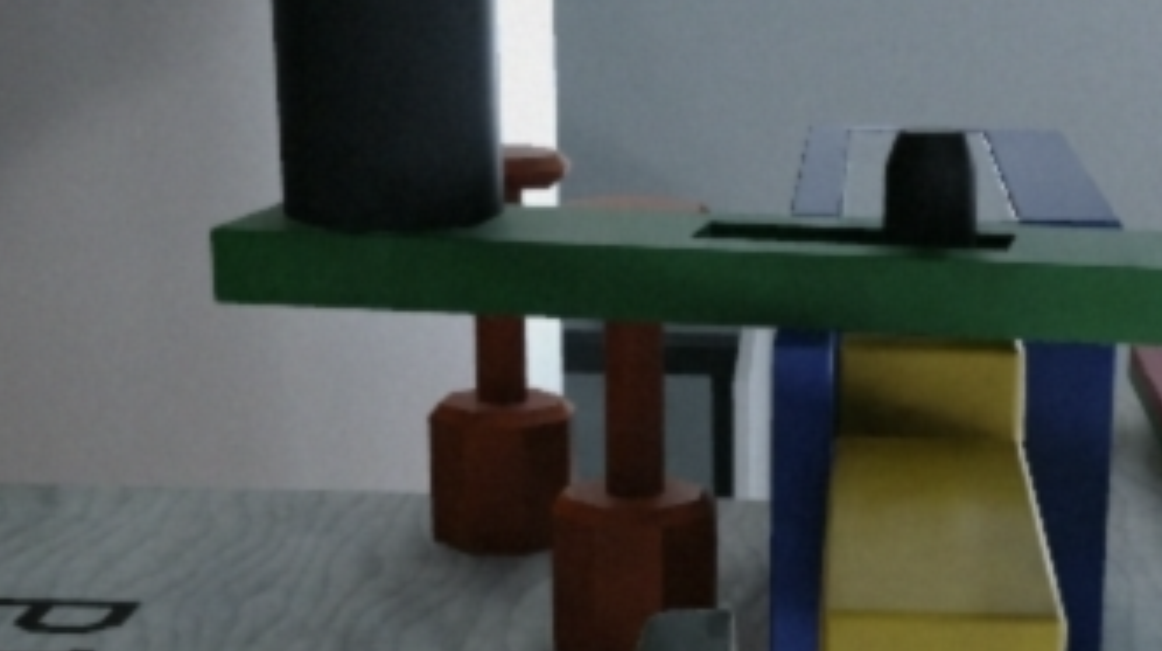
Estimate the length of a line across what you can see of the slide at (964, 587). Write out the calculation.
Actual size ≈ 1.9 cm
Edge pixels: (822, 584), (1056, 590)
Size in the image = sqrt((1056 - 822)^2 + (590 - 584)^2) = 234 px
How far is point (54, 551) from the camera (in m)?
0.374
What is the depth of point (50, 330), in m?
0.531
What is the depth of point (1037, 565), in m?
0.206
